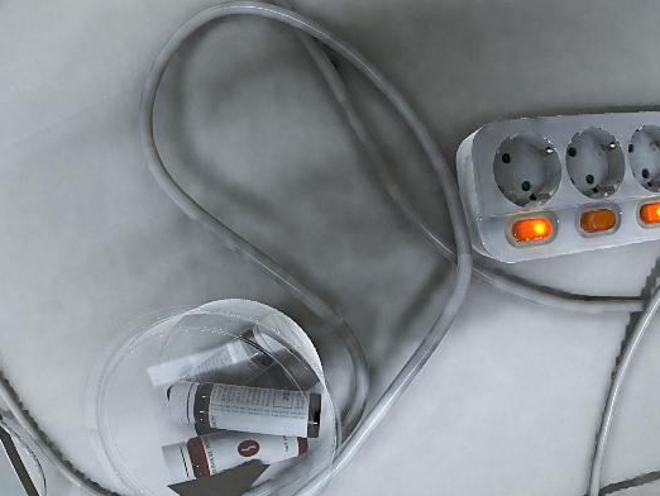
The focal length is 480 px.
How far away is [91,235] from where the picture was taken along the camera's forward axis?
0.27 meters

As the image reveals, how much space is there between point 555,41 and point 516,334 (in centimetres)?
18.7

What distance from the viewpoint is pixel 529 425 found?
277 mm

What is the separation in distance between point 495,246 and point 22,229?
285 millimetres

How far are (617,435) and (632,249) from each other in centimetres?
13.2

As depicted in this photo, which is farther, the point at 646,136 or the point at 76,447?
the point at 76,447

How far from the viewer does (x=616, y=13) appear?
0.853 ft

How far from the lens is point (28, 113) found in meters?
0.26

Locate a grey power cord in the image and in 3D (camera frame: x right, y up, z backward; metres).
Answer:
(306, 34), at (-0.013, 0.121, -0.252)

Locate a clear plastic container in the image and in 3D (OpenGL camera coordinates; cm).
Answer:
[293, 330], at (-1.8, -4.2, -24.1)

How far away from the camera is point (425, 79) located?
0.26 meters

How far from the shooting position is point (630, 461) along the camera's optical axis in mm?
281

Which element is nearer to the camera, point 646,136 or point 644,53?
point 646,136

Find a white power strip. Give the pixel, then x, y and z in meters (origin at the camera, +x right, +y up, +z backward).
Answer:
(560,184), at (0.119, 0.034, -0.226)

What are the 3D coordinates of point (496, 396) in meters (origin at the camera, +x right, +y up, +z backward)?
(0.104, -0.092, -0.275)

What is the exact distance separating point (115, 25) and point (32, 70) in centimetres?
6.5

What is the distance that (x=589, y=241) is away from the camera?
23.3cm

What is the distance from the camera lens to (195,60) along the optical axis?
260mm

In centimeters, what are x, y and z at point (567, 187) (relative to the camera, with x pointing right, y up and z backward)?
(12.3, 3.2, -22.6)
